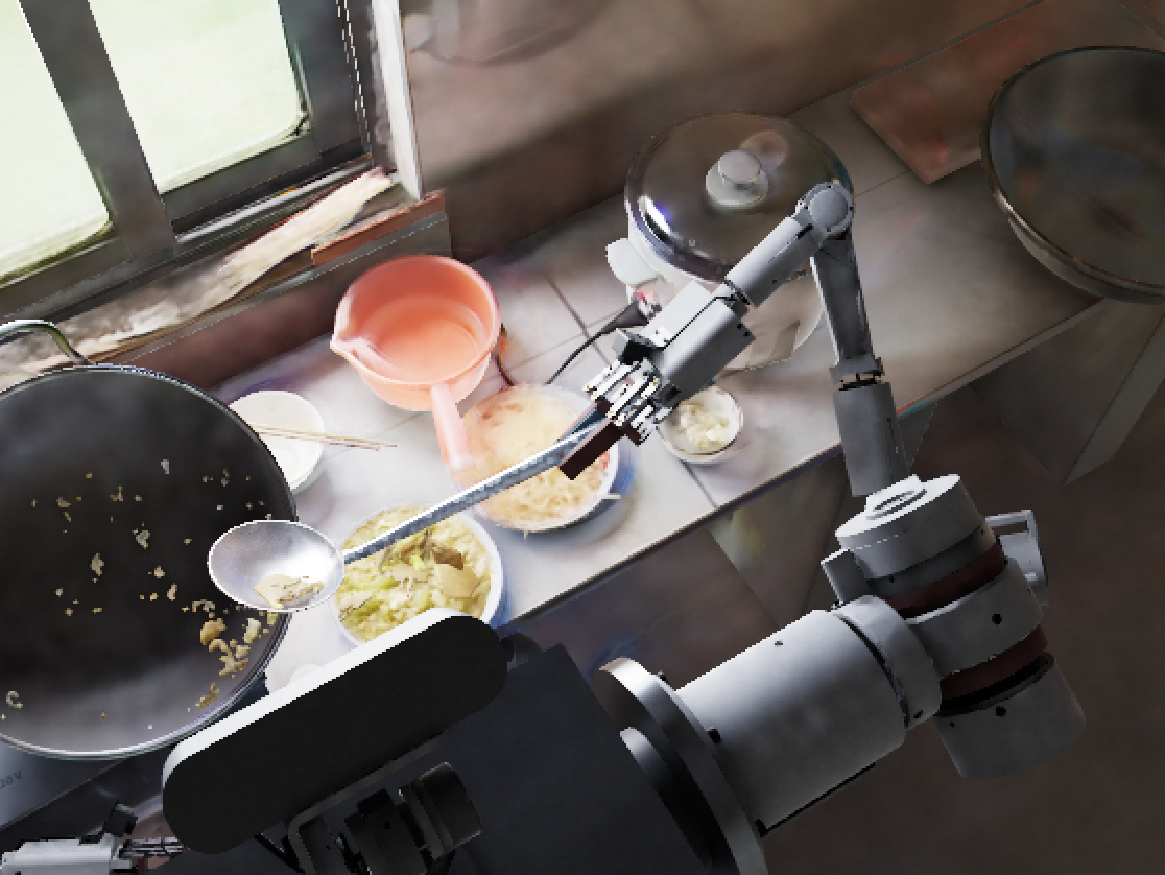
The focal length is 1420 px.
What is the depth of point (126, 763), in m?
1.35
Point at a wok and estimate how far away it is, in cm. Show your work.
Position in the image: (145, 475)
Edge pixels: (5, 743), (186, 382)
Span in pixels = √((186 − 5)² + (743 − 382)²) = 404 px
Actual span ≈ 35.8 cm
Depth = focal length × actual span ÷ span in pixels = 1420 × 35.8 ÷ 404 = 125.8 cm
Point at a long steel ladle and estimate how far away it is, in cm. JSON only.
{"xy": [274, 548], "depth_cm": 125.6}
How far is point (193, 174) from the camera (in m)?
1.58
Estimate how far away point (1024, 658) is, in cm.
84.2
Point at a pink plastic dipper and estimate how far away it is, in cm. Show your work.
Position in the image: (406, 341)
Edge pixels: (388, 402), (498, 303)
Span in pixels = √((498 − 388)² + (402 − 303)²) = 148 px
Actual span ≈ 16.9 cm
Depth = focal length × actual span ÷ span in pixels = 1420 × 16.9 ÷ 148 = 162.1 cm
